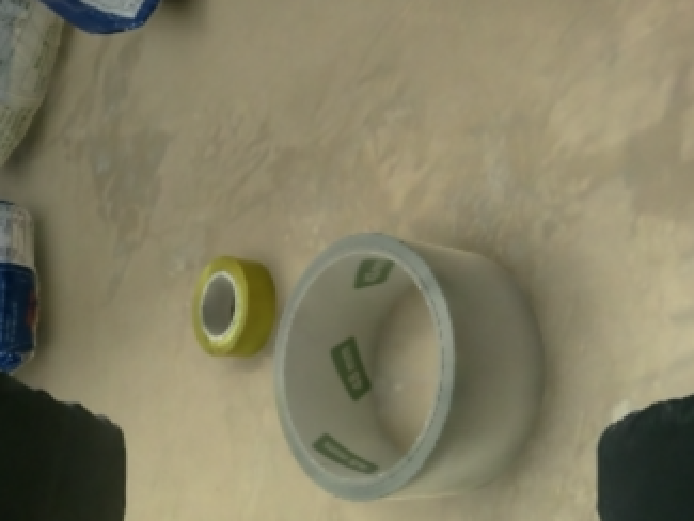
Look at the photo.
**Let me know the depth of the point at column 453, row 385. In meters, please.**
0.244 meters.

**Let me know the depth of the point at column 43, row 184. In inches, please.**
25.1 inches.

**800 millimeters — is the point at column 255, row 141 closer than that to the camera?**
Yes.

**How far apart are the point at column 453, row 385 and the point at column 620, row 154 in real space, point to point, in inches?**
3.6 inches.

